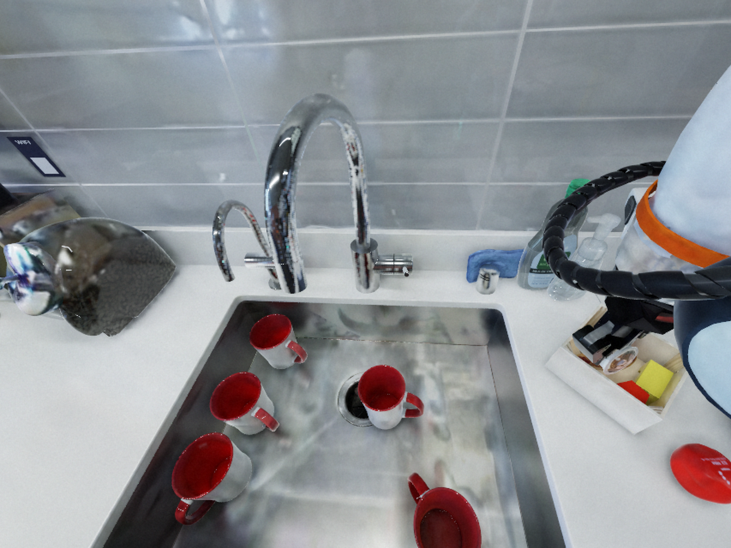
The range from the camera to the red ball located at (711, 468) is 12 in.
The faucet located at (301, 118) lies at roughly 10 in from the camera.
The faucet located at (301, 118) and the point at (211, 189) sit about 15 in from each other.
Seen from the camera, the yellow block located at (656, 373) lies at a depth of 15 in.
